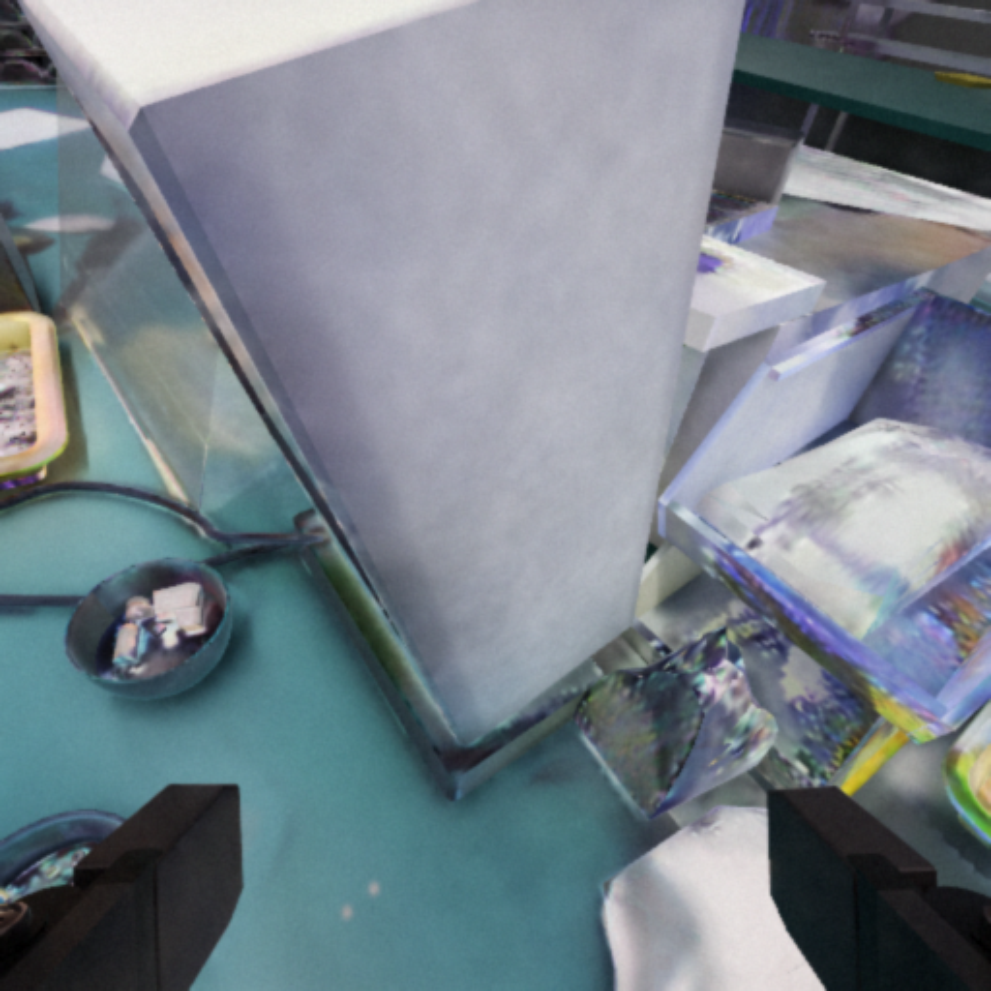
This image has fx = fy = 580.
> What left/right and up/down correction puts pixel 490,624 dead ahead of the jaws?
left: 0.3 cm and up: 0.9 cm
> How far forward is the small round bowl @ 180,600, measured from the fingertips along where the gripper points?
18.4 cm
> State the distance between the gripper fingertips and the yellow parts tray @ 53,428.
36.1 cm
> Before grasping pixel 446,897, what lateral and vertical alignment move is needed?
left: 1.9 cm and down: 9.9 cm
